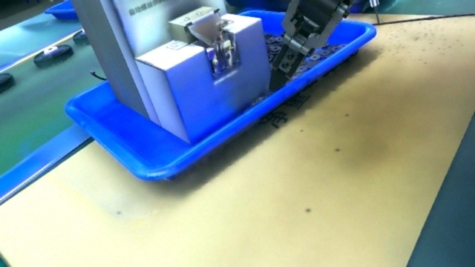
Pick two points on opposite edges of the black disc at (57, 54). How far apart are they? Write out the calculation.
Real size ≈ 7.3 cm
Endpoints: (34, 62), (72, 49)
Size in pixels = √((72 - 34)² + (62 - 49)²) = 40 px
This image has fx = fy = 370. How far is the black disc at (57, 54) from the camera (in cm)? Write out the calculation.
Distance = focal length · real size / size in pixels = 370 · 7.3 / 40 = 67.5 cm
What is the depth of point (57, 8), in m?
1.02
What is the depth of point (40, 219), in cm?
33.5
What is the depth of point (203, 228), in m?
0.29
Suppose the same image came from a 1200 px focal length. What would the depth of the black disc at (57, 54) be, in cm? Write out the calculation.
Distance = focal length · real size / size in pixels = 1200 · 7.3 / 40 = 219.0 cm
